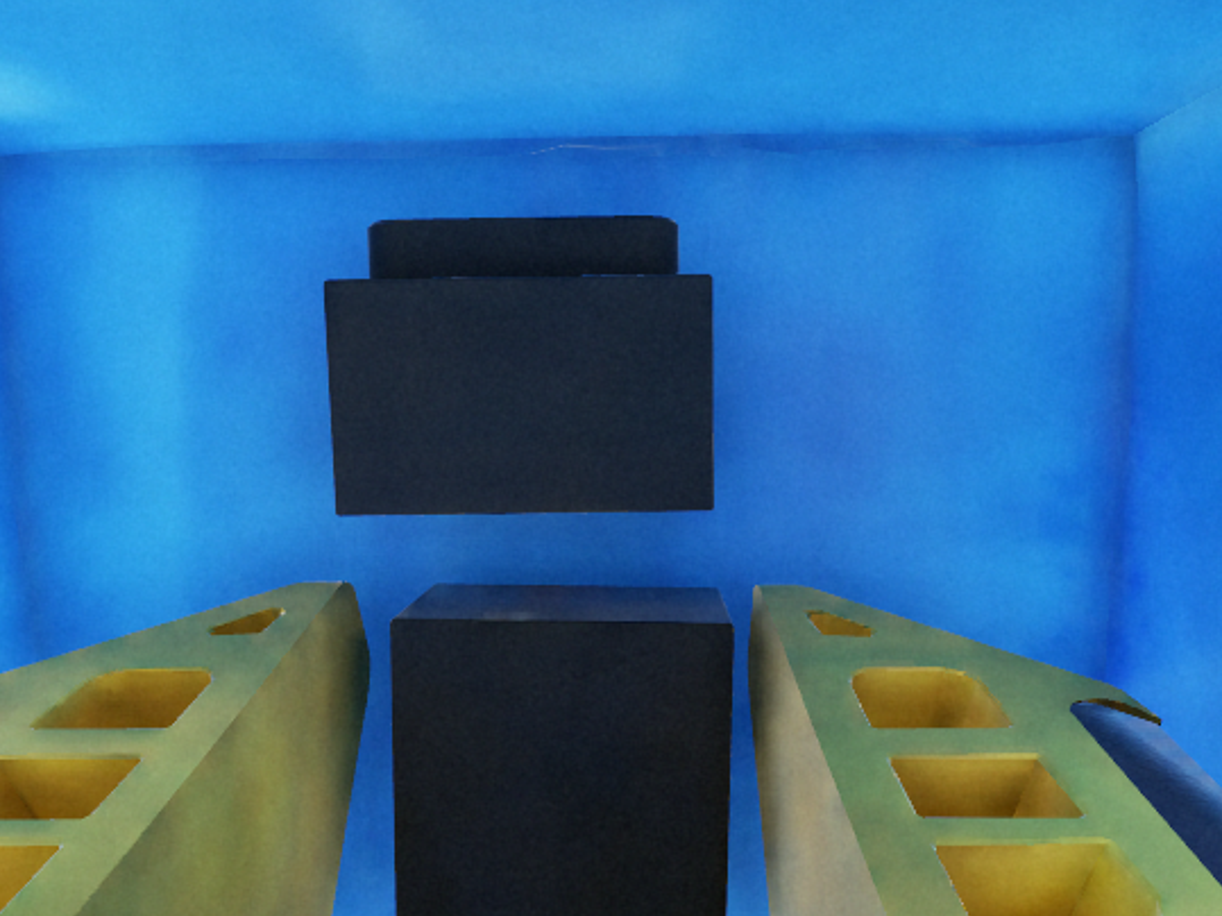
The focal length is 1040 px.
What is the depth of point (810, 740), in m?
0.08
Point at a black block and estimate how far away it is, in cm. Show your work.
Location: (570, 772)
Opposite edges: (392, 761), (729, 767)
Size in pixels = √((729 - 392)² + (767 - 761)²) = 337 px
Physical size ≈ 3.1 cm
Distance = focal length · physical size / size in pixels = 1040 · 3.1 / 337 = 9.6 cm
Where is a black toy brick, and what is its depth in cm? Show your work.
Location: (499, 350)
Opposite edges: (327, 368), (714, 362)
Size in pixels = √((714 - 327)² + (368 - 362)²) = 387 px
Physical size ≈ 3.2 cm
Distance = focal length · physical size / size in pixels = 1040 · 3.2 / 387 = 8.6 cm
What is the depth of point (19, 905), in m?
0.06
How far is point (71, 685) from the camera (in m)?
0.08
